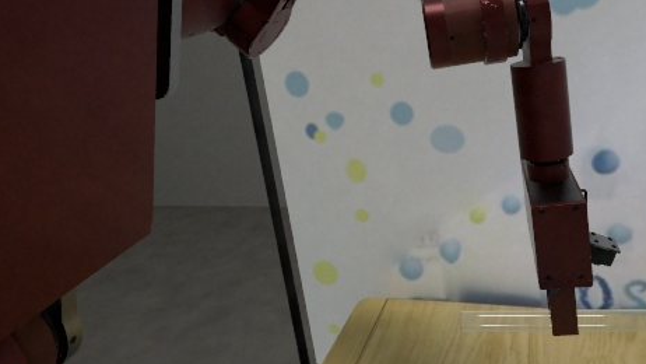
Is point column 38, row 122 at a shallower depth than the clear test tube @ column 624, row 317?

Yes.

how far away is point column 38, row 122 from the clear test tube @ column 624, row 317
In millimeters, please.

514 millimeters.

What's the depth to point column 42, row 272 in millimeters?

461 millimeters.

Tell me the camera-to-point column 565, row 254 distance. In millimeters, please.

432 millimeters.

